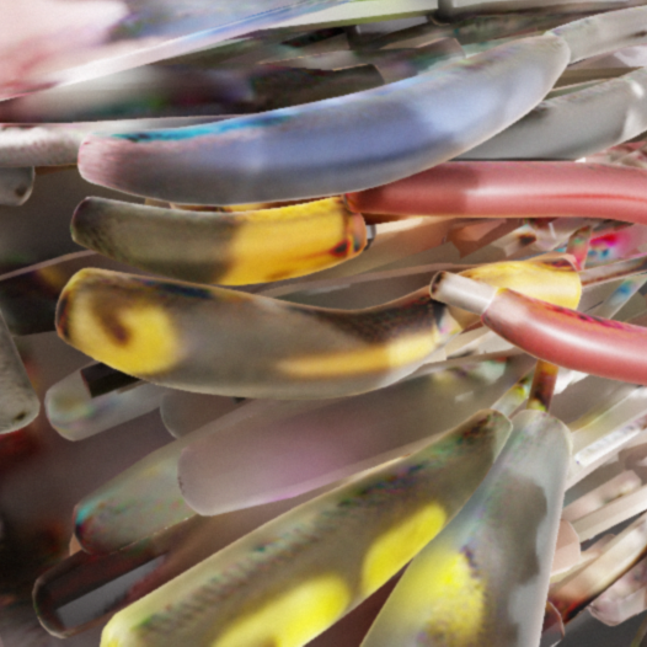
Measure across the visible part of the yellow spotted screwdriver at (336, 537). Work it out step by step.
Physical size ≈ 2.0 cm
Endpoints: (313, 498), (371, 594)
Apparent size = sqrt((371 - 313)^2 + (594 - 498)^2) = 112 px
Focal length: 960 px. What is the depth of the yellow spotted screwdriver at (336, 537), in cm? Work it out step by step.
Distance = focal length * physical size / apparent size = 960 * 2.0 / 112 = 17.1 cm
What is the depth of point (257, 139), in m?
0.15
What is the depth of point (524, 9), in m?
0.27
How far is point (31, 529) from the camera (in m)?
0.24
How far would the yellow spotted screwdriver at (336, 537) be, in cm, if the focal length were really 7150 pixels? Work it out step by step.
Distance = focal length * physical size / apparent size = 7150 * 2.0 / 112 = 127.7 cm
